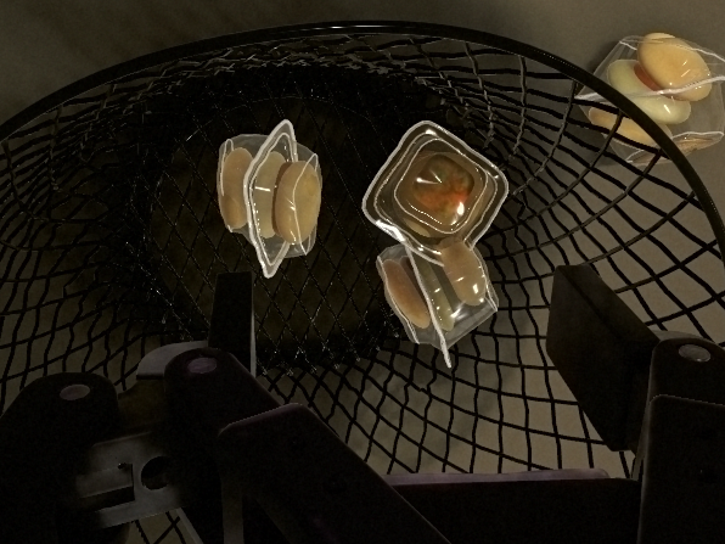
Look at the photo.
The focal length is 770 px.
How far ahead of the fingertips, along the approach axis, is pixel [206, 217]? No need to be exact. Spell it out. ten centimetres
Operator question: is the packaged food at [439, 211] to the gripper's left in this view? no
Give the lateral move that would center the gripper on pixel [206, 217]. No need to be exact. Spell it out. five centimetres left
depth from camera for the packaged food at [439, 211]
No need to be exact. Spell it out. twenty-three centimetres
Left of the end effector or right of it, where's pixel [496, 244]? right
